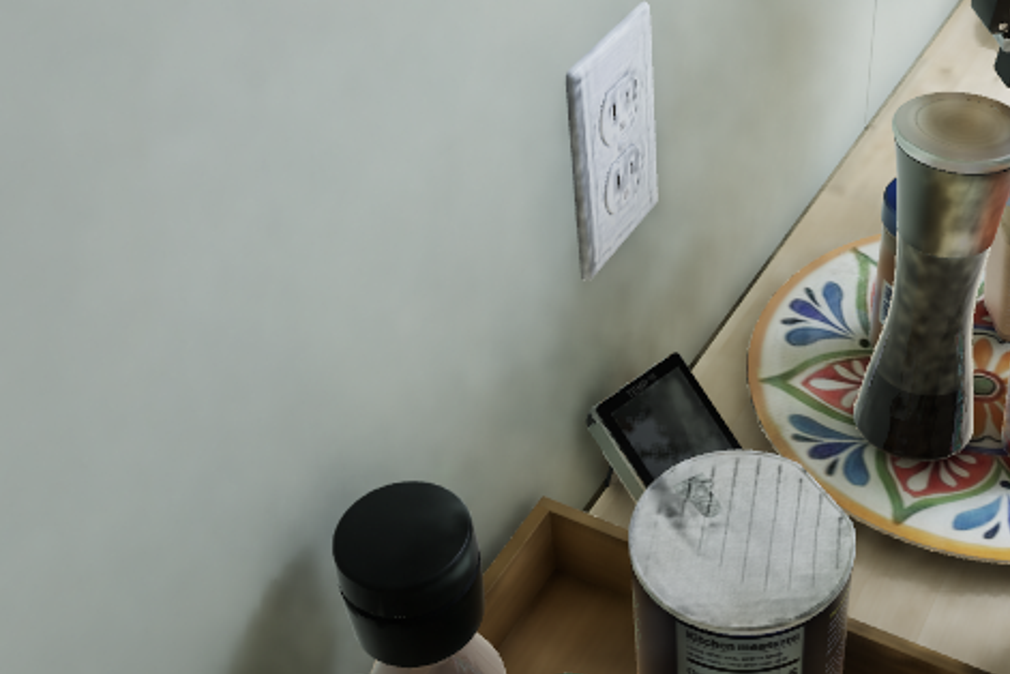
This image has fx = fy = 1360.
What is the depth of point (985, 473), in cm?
71.9
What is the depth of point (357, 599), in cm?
46.1
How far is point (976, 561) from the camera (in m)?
0.681
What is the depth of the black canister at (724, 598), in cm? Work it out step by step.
Real size: about 7.9 cm
Edge pixels: (633, 598), (848, 598)
Apparent size = 848 - 633 = 215 px
Depth = focal length * real size / apparent size = 1360 * 7.9 / 215 = 50.0 cm
